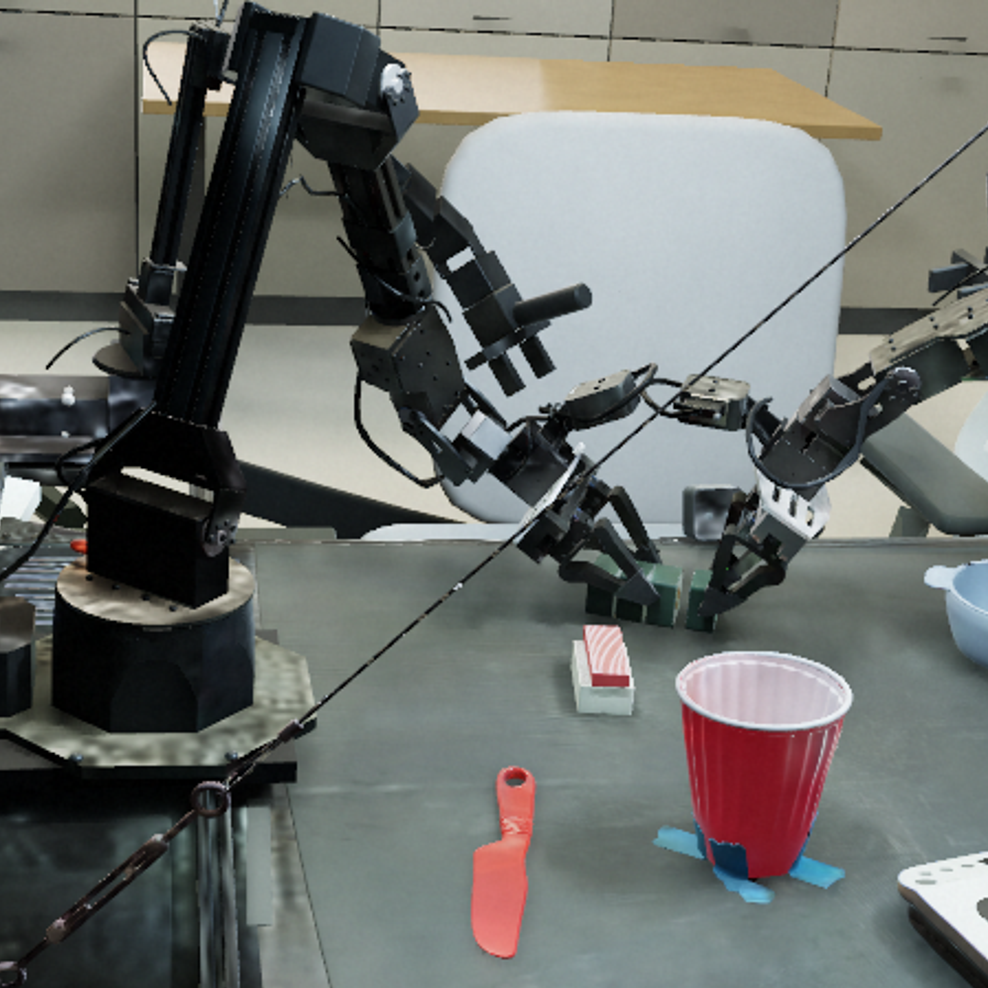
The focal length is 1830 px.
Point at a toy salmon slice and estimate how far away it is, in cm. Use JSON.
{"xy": [604, 667], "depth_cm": 125.3}
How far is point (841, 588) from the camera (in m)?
1.486
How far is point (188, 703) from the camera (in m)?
1.118
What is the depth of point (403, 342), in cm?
129.9
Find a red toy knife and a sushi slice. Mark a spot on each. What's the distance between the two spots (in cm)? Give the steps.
Red toy knife: at (496, 885), depth ≈ 105.4 cm
Sushi slice: at (663, 610), depth ≈ 138.8 cm
Offset in the image plane ≈ 19.5 cm
Depth offset = 138.8 - 105.4 = 33.4 cm
Distance = √(offset in the image plane² + depth offset²) = √(19.5² + 33.4²) = 38.7 cm
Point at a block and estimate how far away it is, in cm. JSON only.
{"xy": [617, 698], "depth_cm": 125.4}
